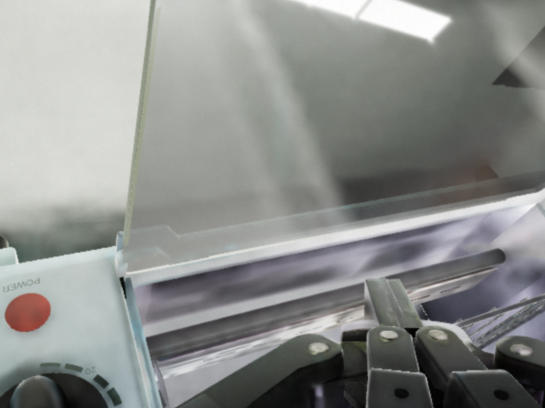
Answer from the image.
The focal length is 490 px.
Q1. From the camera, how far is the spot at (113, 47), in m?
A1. The camera is 0.15 metres from the spot at (113, 47).

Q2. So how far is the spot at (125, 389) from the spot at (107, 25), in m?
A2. Roughly 0.11 metres in a straight line.

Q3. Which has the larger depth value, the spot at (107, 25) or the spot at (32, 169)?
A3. Looks like the spot at (32, 169).

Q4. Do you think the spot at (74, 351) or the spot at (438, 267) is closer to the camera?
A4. The spot at (74, 351) is closer.

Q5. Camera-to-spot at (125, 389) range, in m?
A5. Depth: 0.16 metres.

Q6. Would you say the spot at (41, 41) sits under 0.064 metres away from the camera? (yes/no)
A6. No

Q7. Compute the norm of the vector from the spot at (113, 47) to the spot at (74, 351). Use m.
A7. Best guess: 0.10 metres.

